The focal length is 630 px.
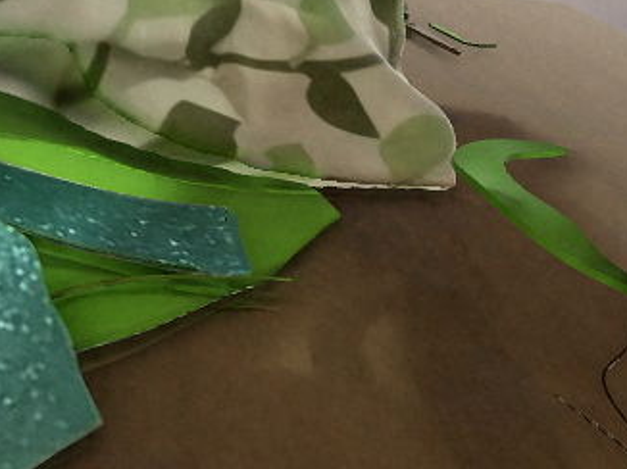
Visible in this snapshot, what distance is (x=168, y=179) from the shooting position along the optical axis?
0.796ft

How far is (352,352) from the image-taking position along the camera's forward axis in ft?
0.609

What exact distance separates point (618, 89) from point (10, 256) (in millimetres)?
454

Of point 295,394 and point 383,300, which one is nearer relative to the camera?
point 295,394

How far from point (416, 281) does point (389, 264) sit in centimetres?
1.2

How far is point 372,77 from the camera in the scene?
30.8 centimetres

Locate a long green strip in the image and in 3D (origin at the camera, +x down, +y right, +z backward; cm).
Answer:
[481,154], at (-2.1, 4.6, -19.0)

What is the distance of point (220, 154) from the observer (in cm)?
24.6

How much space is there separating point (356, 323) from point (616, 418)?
0.249ft

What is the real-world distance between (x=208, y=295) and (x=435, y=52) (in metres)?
0.368

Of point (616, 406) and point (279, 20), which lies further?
point (279, 20)

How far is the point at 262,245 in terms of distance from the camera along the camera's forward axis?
21.9 cm

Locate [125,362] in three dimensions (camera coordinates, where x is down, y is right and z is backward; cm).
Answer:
(3.5, -5.1, -16.5)

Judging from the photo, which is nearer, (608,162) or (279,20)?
(279,20)

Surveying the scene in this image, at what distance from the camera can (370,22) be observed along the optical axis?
0.365 m

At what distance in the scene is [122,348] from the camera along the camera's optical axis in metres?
0.169

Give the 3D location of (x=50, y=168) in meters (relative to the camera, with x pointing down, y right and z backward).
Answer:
(-0.023, -0.091, -0.214)

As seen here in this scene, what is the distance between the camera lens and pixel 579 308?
0.748ft
